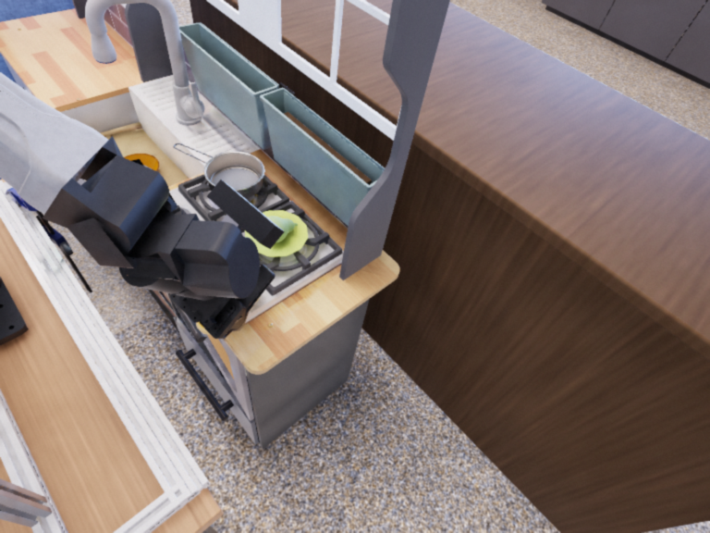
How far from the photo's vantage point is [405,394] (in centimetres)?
113.2

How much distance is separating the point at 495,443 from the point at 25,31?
145.4 centimetres

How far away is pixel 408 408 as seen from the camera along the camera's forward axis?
1.110 metres

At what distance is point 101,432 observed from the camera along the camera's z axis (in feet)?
1.652

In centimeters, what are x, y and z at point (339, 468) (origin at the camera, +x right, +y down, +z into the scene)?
(-3.6, 47.2, 100.3)

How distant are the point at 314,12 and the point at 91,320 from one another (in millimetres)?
749

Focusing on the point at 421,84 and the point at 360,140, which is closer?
the point at 421,84

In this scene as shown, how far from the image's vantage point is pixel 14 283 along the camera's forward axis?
606mm

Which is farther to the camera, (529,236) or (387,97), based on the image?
(387,97)

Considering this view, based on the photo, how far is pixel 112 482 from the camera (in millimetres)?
474

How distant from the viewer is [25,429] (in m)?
0.496

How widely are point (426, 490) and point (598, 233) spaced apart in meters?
0.714

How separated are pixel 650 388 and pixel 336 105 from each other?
70.3 cm

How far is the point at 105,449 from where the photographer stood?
494mm

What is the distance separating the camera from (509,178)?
0.649 m

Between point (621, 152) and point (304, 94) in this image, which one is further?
point (304, 94)

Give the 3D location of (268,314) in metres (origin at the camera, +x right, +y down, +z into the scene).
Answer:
(-0.126, 0.069, 0.625)
